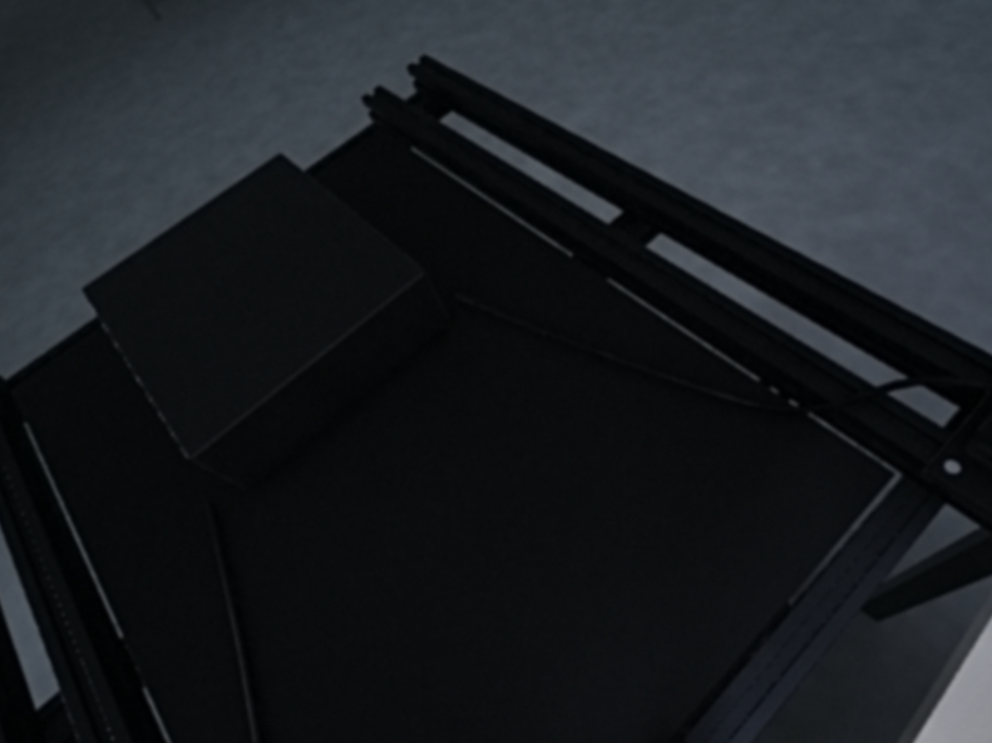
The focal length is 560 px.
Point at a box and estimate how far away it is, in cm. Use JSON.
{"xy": [280, 252], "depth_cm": 50.6}
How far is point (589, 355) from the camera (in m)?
0.48
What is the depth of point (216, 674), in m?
0.41
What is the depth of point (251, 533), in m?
0.46
